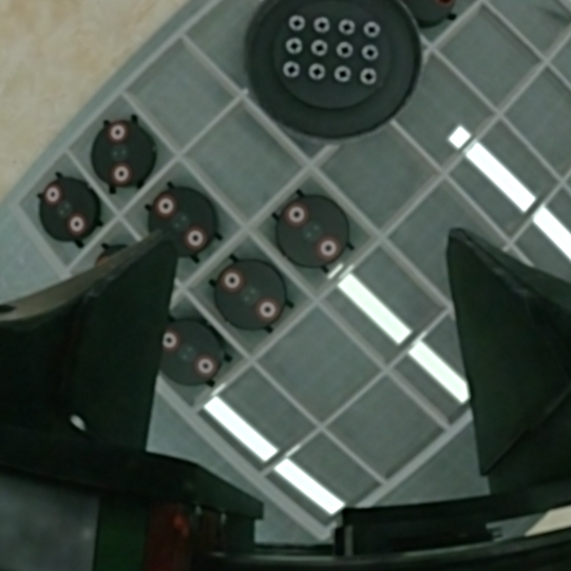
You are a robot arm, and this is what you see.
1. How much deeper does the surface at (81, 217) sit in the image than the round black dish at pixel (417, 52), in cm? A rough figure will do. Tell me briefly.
That's about 4 centimeters.
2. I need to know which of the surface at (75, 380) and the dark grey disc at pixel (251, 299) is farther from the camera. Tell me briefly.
The dark grey disc at pixel (251, 299) sits farther back.
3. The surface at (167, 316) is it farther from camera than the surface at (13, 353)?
Yes.
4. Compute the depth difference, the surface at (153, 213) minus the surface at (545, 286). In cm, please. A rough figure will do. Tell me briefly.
22 centimeters more distance.
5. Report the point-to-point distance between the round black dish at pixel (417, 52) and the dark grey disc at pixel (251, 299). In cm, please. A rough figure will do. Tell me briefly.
approx 18 centimeters
